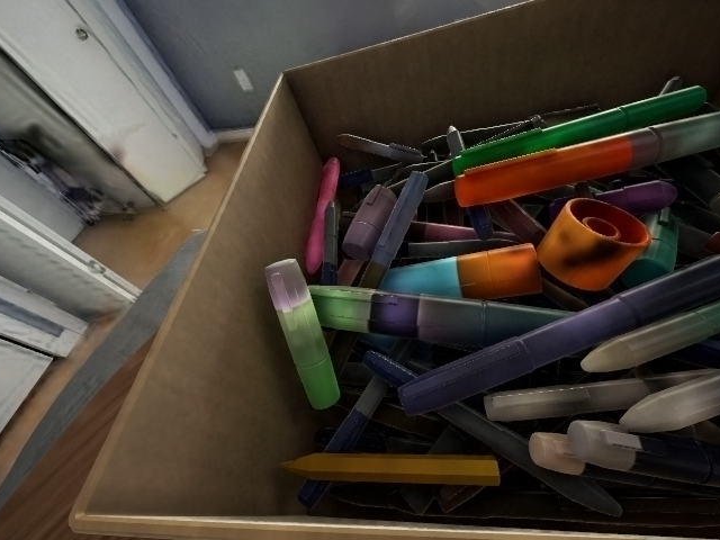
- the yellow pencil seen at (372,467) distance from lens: 9.5 cm
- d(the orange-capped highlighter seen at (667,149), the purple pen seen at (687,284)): 6.5 cm
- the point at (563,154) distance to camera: 12.3 cm
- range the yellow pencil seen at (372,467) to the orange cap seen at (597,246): 9.5 cm
